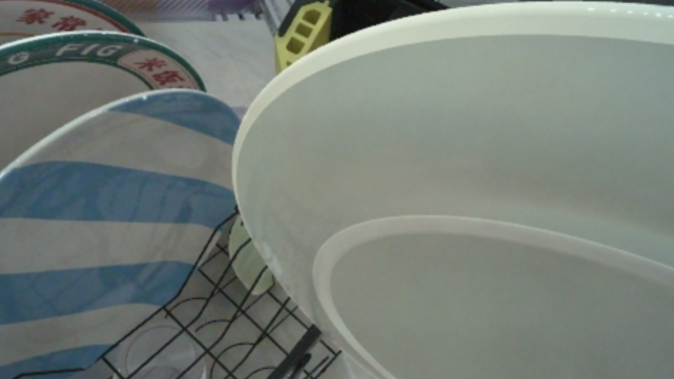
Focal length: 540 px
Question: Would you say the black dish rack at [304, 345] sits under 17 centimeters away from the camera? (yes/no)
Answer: no

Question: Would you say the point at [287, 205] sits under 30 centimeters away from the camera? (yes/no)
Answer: yes

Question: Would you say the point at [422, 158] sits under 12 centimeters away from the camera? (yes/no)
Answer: yes

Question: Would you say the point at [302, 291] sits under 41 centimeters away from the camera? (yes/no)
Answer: yes

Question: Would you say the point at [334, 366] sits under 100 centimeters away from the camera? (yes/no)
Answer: yes

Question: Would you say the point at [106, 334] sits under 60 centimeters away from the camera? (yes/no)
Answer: yes

